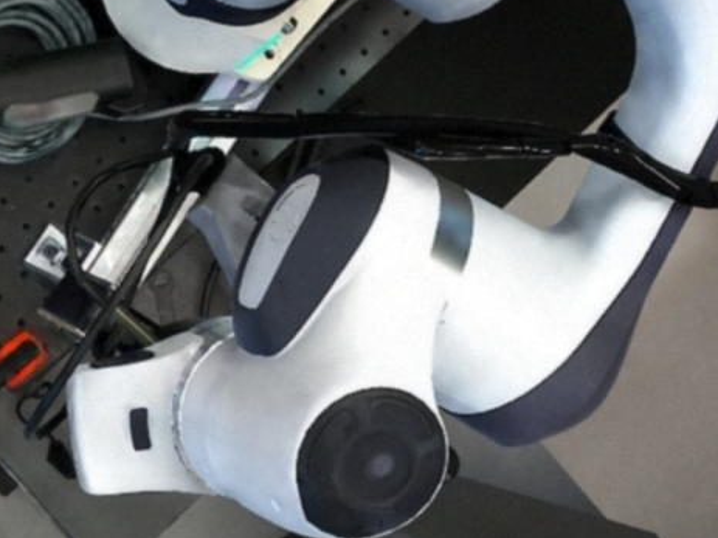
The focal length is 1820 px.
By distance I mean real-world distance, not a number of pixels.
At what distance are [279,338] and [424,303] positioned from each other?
6.5 centimetres

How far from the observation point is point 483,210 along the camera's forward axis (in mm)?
837

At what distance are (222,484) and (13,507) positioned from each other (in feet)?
4.170

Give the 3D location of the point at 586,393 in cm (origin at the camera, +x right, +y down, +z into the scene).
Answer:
(10.5, 5.8, 84.6)

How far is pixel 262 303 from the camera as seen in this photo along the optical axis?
0.805 metres

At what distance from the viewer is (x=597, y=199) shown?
0.857 m

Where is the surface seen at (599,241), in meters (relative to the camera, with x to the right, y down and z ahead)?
(0.111, -0.013, 0.848)

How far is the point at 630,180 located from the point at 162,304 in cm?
62.7

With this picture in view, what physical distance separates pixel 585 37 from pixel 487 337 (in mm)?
777

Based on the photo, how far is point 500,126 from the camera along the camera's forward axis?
0.793 meters

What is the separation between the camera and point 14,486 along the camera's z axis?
78.69 inches

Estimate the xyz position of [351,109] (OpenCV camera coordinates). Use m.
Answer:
(-0.006, -0.127, 1.462)

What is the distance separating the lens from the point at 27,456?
1349mm

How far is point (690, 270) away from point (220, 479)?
1676 mm

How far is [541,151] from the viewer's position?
79.1 cm

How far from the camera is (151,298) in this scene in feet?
4.580

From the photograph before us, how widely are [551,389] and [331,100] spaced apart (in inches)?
25.58

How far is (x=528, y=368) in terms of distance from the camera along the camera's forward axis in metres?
0.835
